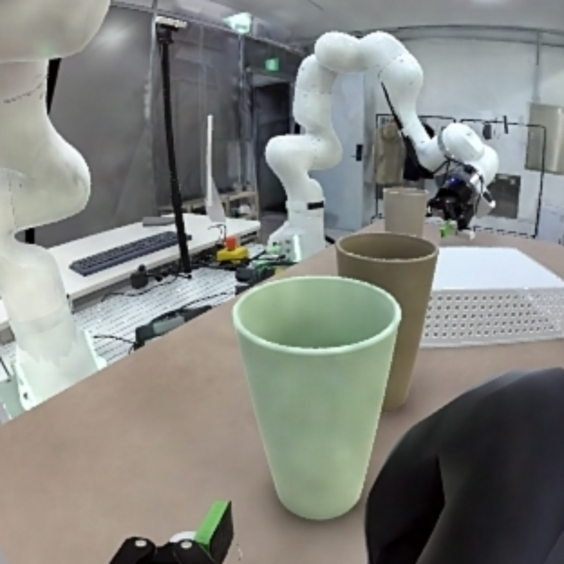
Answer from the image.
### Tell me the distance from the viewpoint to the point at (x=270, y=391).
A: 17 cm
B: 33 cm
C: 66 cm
A: 17 cm

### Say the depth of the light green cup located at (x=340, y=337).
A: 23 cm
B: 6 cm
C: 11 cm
A: 23 cm

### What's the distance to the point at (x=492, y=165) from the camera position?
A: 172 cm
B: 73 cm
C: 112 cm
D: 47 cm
B: 73 cm

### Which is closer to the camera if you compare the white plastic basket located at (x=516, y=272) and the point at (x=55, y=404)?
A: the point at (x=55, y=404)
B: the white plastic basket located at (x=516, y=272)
A: the point at (x=55, y=404)

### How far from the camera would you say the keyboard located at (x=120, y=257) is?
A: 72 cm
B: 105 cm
B: 105 cm

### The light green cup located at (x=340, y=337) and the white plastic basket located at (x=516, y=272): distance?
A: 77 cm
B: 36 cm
B: 36 cm

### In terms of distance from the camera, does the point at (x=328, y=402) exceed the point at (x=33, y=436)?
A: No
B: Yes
A: No

